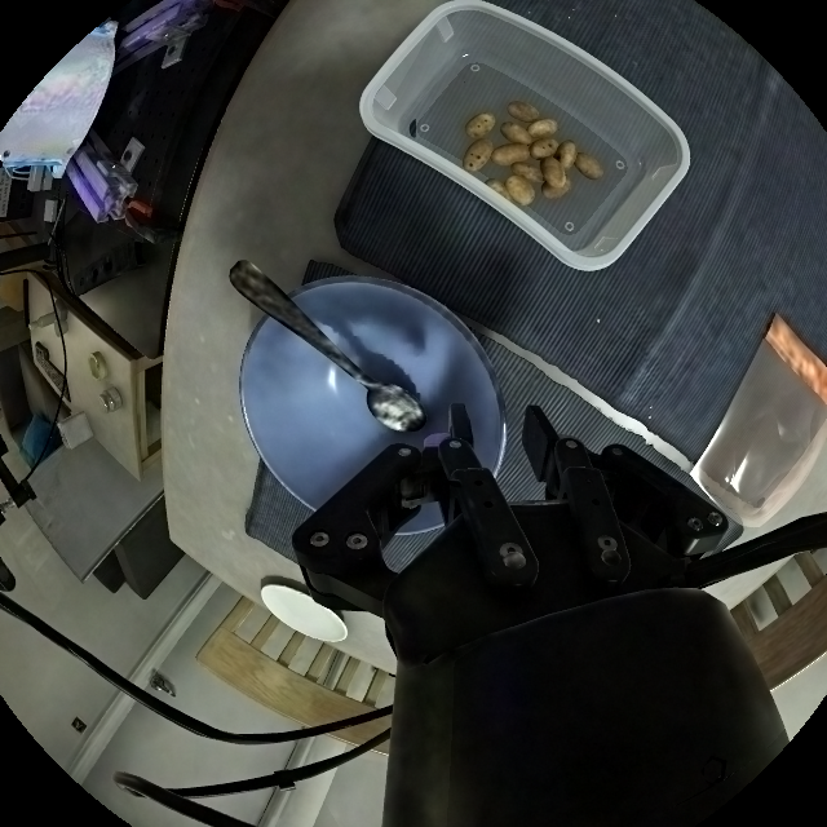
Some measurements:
| the grey spoon at pixel column 392, row 397 approach depth from fingertips | 4.9 centimeters |
| gap fingertips point column 199, row 147 | 34.7 centimeters |
| distance from camera to point column 137, row 346 | 32.6 centimeters |
| the grey spoon at pixel column 392, row 397 L/R of the gripper | Left |
